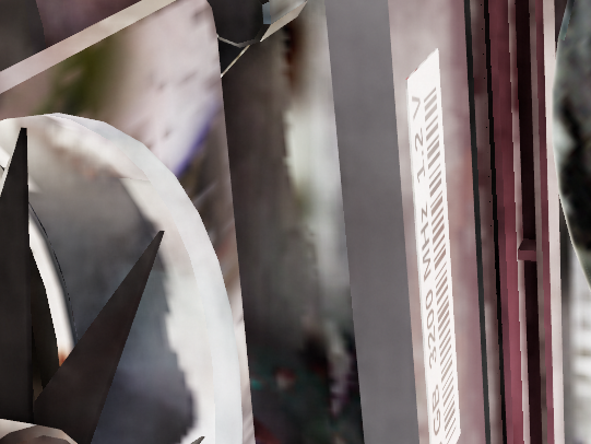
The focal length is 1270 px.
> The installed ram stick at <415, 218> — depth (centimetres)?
About 13.1 centimetres.
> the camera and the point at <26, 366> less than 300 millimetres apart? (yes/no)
Yes.
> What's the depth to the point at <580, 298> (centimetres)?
About 16.3 centimetres.
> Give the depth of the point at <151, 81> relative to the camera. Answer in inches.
About 4.9 inches.
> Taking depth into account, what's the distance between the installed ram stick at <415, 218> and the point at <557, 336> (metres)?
About 0.042 metres.
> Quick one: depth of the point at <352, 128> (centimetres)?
About 12.6 centimetres.
